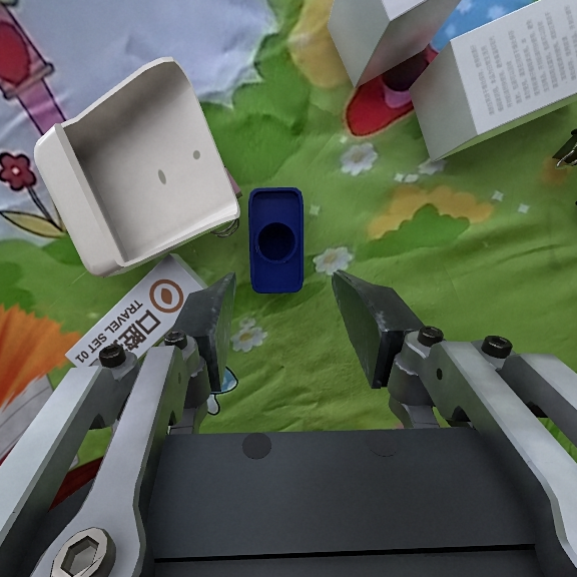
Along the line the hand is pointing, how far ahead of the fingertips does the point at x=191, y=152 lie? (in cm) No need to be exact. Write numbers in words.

two centimetres

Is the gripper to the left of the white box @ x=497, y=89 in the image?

yes

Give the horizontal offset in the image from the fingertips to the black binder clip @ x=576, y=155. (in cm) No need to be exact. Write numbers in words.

fifteen centimetres right

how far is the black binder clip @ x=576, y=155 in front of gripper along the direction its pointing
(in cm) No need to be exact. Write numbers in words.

four centimetres

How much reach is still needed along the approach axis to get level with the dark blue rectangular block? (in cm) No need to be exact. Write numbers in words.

three centimetres

